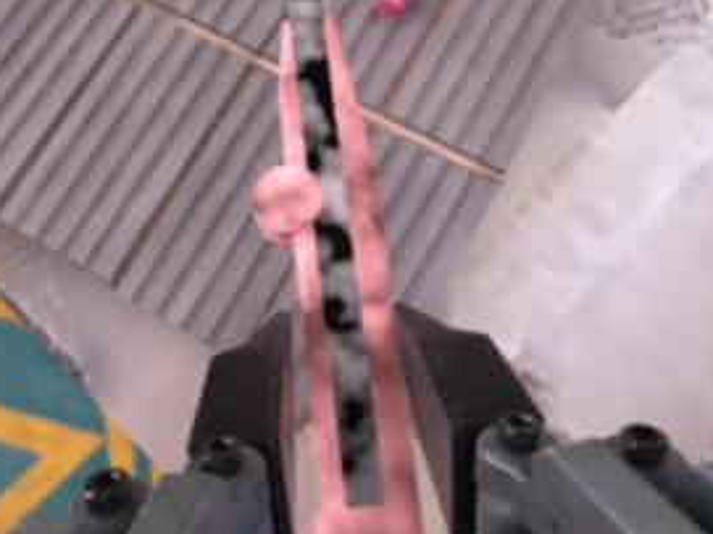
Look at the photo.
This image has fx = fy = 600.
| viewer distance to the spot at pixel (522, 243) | 0.220 m |
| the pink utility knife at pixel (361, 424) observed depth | 0.123 m |
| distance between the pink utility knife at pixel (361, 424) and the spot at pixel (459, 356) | 0.035 m |
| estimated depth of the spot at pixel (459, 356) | 0.098 m |
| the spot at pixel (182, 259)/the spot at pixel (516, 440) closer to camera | The spot at pixel (516, 440) |
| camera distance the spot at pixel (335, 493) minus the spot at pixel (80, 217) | -0.083 m |
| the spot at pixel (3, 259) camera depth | 0.212 m |
